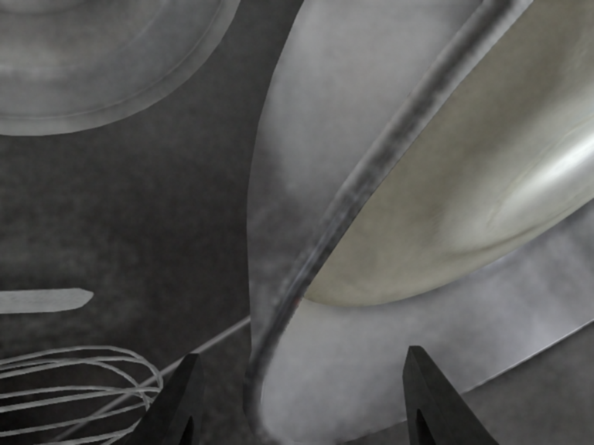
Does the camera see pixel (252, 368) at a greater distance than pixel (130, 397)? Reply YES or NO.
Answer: NO
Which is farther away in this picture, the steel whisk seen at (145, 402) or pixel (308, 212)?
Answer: steel whisk seen at (145, 402)
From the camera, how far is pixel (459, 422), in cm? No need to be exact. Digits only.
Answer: 9
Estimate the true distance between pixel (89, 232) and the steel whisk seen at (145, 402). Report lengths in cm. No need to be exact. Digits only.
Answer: 11
